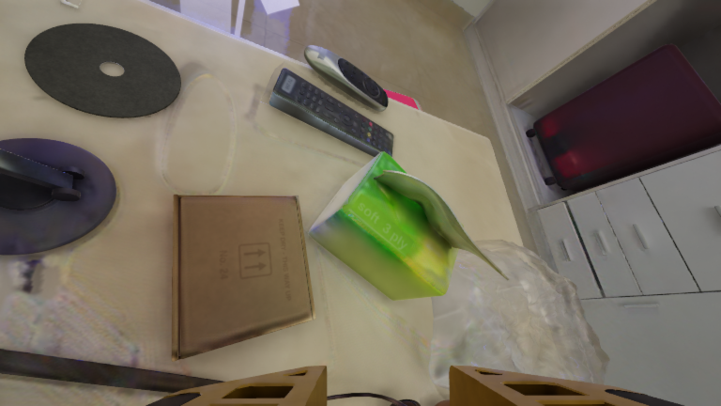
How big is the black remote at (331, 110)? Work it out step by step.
Real size: about 17.6 cm
Opposite edges: (269, 80), (395, 141)
Size in pixels = sqrt((395 - 269)^2 + (141 - 80)^2) = 140 px
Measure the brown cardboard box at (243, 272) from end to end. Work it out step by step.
Real size: about 10.7 cm
Opposite edges: (243, 341), (244, 195)
Size in pixels = sqrt((244 - 243)^2 + (341 - 195)^2) = 146 px
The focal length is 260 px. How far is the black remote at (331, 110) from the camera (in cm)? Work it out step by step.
Depth = focal length * real size / size in pixels = 260 * 17.6 / 140 = 32.7 cm
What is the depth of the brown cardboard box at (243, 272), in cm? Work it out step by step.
Depth = focal length * real size / size in pixels = 260 * 10.7 / 146 = 19.1 cm
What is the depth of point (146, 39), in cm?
25.3
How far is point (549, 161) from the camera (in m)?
1.520
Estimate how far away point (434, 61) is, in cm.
156.4
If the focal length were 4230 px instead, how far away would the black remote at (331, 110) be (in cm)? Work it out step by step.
Depth = focal length * real size / size in pixels = 4230 * 17.6 / 140 = 531.8 cm
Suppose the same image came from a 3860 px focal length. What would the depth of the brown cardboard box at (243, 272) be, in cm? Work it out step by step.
Depth = focal length * real size / size in pixels = 3860 * 10.7 / 146 = 282.9 cm
